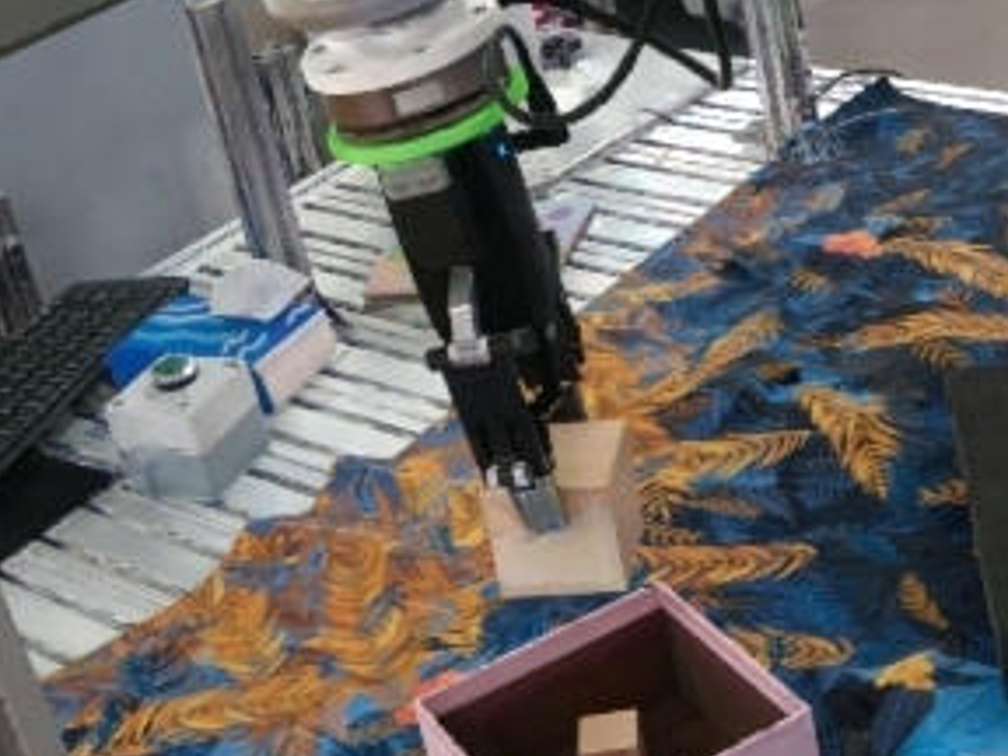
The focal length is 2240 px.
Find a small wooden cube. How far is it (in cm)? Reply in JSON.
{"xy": [610, 743], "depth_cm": 112.2}
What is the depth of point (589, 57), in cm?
205.5
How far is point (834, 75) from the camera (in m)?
1.955
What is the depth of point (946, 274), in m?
1.580
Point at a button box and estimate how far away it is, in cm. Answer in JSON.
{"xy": [211, 404], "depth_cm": 147.3}
